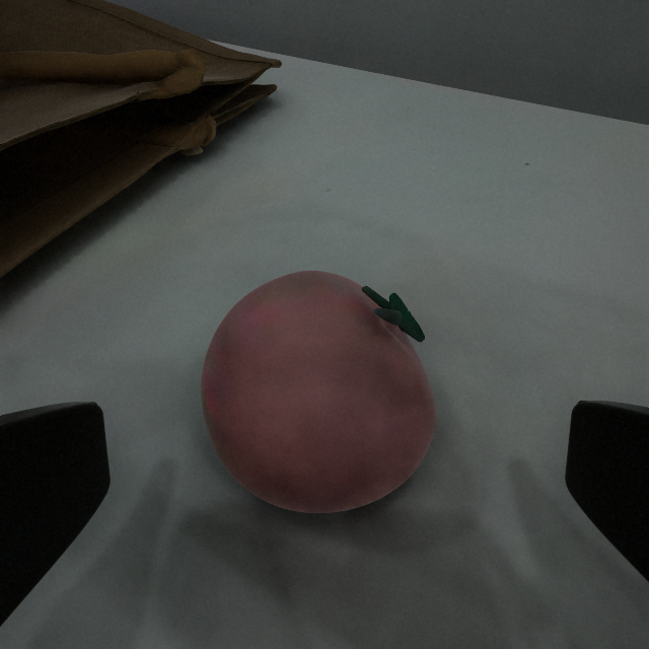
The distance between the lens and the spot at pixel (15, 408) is 0.12 m.
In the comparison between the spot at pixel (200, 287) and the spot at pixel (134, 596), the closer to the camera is the spot at pixel (134, 596).
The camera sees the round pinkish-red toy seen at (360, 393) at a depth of 0.07 m.
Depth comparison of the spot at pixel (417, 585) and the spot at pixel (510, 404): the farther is the spot at pixel (510, 404).
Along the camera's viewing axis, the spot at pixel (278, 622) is 0.09 m out.
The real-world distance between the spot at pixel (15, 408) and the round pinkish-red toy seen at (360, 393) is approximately 0.13 m.
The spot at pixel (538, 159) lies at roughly 0.23 m from the camera.
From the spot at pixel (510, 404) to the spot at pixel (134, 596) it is 0.12 m.
